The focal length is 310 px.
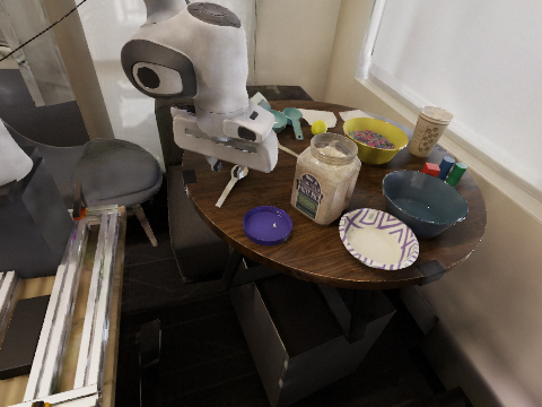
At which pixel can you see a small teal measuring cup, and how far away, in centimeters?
(291, 112), 95.4 centimeters

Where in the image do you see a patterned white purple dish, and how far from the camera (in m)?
(378, 242), 0.589 m

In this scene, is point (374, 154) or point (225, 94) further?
point (374, 154)

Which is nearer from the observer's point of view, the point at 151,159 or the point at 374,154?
the point at 374,154

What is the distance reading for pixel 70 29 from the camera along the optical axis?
1678mm

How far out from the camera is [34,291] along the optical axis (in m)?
0.725

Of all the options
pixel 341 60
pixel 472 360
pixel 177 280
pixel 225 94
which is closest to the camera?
pixel 225 94

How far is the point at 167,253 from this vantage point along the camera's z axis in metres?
1.863

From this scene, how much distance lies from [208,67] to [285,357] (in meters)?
0.800

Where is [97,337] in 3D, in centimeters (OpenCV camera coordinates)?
(-34.1, 26.4, 62.1)

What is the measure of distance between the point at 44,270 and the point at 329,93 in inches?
80.09

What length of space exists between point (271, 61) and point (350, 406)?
202.0 cm

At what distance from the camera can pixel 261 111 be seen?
20.59 inches

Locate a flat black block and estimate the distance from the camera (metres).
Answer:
[34, 314], 0.648 metres

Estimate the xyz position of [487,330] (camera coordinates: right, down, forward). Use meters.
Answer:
(0.899, 0.527, 1.224)

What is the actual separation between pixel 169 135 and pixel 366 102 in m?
1.176

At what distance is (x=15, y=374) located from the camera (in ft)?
1.919

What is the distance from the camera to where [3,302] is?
2.173 ft

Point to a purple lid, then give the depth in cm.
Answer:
(267, 232), 58.2 cm

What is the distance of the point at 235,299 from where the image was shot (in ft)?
4.675

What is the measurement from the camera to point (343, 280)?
0.519 m
